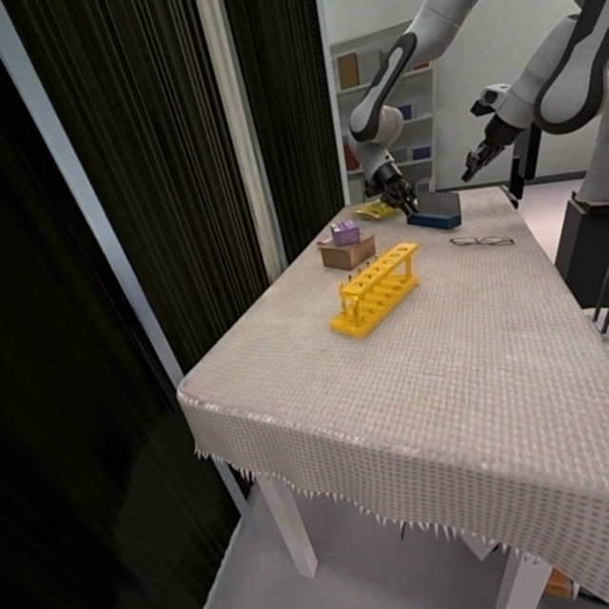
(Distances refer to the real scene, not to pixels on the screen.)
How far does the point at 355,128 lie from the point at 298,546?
1099 mm

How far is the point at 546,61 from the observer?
0.572 m

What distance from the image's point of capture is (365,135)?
0.866m

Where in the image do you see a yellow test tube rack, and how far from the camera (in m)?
[385, 290], 0.595 m

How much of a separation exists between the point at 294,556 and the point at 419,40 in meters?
1.311

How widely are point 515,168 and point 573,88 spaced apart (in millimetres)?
1538

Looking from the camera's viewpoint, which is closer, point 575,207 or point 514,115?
point 514,115

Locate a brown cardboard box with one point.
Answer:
(366, 249)

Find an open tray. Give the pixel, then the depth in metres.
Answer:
(447, 214), 0.871 metres

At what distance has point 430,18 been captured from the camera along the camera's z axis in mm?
720

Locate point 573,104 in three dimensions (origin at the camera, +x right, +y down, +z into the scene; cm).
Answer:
(45.0, -33.5, 51.2)

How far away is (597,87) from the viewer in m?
0.492

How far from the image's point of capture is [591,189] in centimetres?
77.1

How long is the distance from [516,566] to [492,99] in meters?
0.896

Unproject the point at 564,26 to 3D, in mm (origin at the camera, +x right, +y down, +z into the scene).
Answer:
(459, -491, 540)

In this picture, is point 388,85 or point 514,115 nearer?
point 514,115

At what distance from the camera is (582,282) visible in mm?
850

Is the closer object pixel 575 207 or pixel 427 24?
pixel 427 24

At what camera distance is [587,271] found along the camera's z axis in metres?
0.833

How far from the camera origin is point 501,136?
0.694 meters
